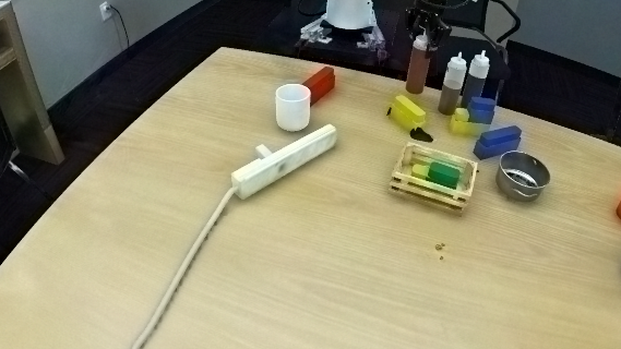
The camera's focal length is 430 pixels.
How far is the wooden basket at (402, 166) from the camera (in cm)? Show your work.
True size ≈ 15.8 cm
Edge pixels: (395, 166), (472, 191)
Size in pixels = √((472 - 395)² + (191 - 166)²) = 81 px
Distance from the camera = focal length × true size / size in pixels = 430 × 15.8 / 81 = 83.9 cm
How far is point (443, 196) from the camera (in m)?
0.812
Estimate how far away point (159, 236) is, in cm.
74.6
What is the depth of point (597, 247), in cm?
80.1
